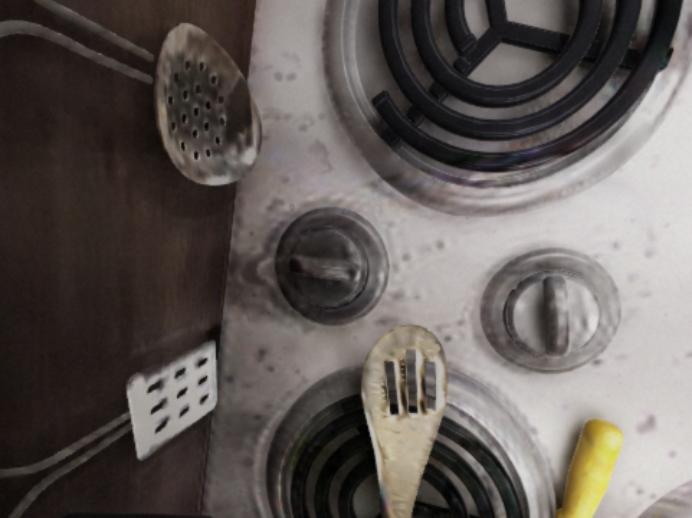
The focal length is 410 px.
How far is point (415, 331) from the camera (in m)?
0.162
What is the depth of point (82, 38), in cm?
10.3
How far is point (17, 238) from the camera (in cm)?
9.8
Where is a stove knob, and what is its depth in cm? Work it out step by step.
Location: (533, 308)
Opposite edges: (553, 270), (553, 358)
Size in the image = 358 - 270 = 88 px
Actual size ≈ 3.4 cm
Distance = focal length · actual size / size in the image = 410 · 3.4 / 88 = 15.8 cm
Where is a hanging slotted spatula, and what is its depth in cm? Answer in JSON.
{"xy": [174, 426], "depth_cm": 15.6}
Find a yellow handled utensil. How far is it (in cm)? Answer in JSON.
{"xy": [593, 442], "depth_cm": 16.3}
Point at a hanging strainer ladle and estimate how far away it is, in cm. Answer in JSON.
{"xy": [245, 115], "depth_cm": 15.7}
